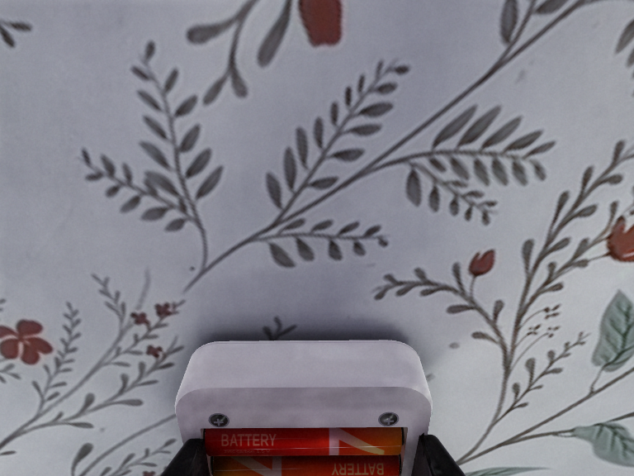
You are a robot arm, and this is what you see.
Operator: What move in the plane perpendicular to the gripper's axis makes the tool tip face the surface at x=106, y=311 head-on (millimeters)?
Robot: Left by 48 mm, then up by 28 mm
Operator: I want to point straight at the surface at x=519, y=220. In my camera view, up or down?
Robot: Up
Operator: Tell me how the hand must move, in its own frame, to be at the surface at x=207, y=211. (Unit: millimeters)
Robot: Left by 22 mm, then up by 53 mm, then forward by 19 mm
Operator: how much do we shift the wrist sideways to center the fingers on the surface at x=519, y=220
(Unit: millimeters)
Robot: Right by 44 mm
